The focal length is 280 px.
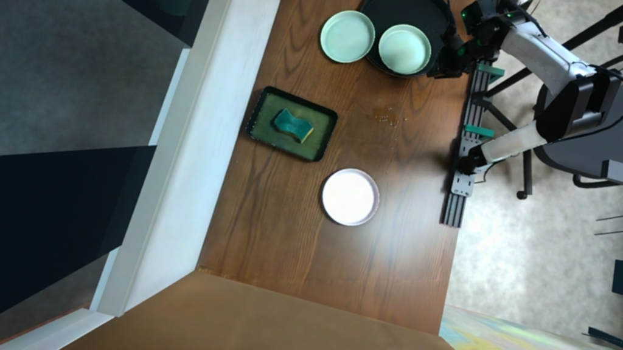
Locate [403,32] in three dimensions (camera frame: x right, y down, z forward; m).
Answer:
(0.335, -0.518, 1.006)

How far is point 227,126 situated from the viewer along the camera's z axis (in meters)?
0.811

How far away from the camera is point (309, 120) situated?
946mm

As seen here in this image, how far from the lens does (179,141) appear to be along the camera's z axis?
1.806 feet

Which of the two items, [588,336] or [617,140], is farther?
[588,336]

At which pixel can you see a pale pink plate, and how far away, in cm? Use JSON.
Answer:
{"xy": [361, 199], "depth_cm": 92.4}

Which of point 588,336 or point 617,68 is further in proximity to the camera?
point 617,68

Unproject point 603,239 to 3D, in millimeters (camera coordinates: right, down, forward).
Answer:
(1808, 397, 1714)

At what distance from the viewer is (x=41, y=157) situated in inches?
12.54

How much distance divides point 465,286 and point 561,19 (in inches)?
75.55

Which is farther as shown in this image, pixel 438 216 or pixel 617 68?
pixel 617 68

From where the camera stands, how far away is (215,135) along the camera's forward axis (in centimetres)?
74.0

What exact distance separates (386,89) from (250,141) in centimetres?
50.9

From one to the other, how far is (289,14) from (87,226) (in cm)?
91.7

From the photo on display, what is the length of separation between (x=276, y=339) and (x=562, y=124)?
71.5 cm

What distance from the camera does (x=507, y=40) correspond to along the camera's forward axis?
611mm

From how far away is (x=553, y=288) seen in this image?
1662mm

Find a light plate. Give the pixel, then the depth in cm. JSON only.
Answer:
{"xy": [410, 52], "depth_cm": 99.7}

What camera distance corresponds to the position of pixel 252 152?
0.931 meters
